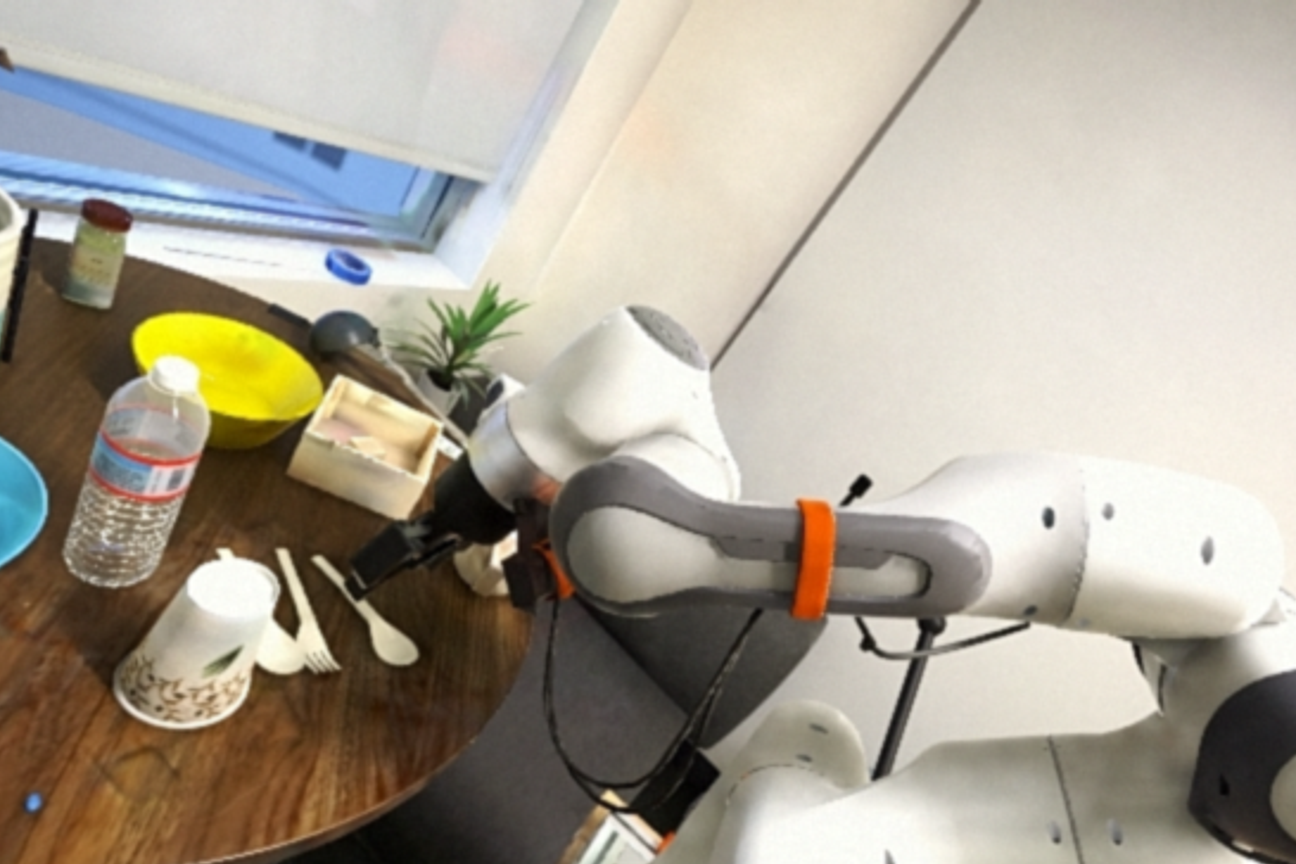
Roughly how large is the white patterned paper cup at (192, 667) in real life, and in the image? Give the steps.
Actual span ≈ 13.0 cm
Endpoints: (148, 723), (270, 572)
Apparent span = √((270 − 148)² + (723 − 572)²) = 194 px
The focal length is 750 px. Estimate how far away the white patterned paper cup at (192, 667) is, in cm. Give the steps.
Depth = focal length × actual span ÷ apparent span = 750 × 13.0 ÷ 194 = 50.3 cm
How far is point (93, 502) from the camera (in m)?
0.533
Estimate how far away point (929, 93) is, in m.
1.631
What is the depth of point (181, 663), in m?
0.497
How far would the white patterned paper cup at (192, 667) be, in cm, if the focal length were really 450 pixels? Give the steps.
Depth = focal length × actual span ÷ apparent span = 450 × 13.0 ÷ 194 = 30.2 cm
